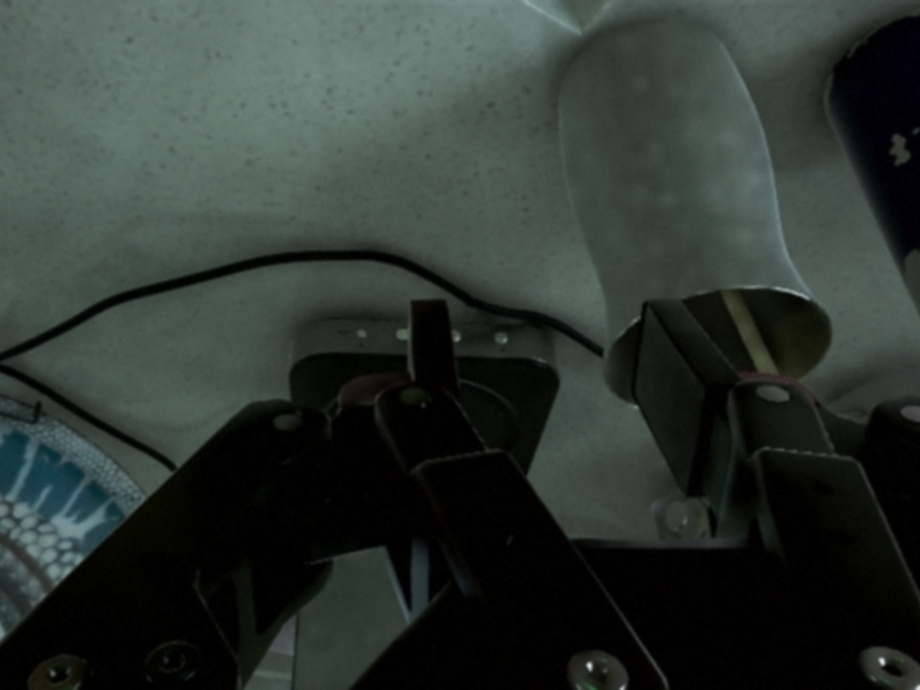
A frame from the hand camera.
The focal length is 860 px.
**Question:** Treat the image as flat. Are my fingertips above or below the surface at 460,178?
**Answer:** below

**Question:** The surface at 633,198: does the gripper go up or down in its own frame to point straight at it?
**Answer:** down

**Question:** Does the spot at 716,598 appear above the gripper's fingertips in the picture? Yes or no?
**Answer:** no

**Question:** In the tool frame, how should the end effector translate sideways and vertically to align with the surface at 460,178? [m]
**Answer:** 0.008 meters right, then 0.043 meters down

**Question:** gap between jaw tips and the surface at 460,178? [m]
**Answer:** 0.298 meters

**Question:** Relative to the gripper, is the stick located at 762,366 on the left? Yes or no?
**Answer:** no

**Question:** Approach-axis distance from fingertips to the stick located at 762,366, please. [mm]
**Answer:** 139 millimeters

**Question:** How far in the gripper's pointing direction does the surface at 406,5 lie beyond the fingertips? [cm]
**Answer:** 24.8 centimeters

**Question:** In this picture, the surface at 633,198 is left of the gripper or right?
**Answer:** right

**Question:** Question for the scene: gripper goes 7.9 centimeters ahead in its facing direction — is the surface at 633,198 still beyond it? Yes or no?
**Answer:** yes

